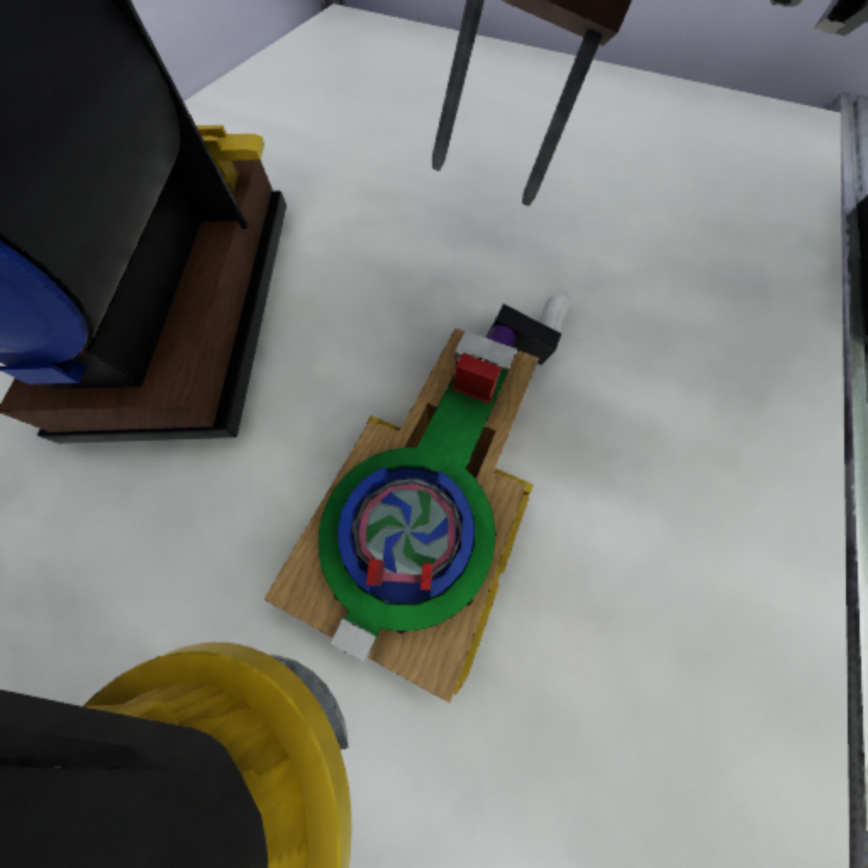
What depth does the camera see the red block at? Tell me briefly.
Answer:
The red block sits about 16.9 cm away.
How broad is the red block? Tell me briefly.
Answer:
Something like 2.2 cm.
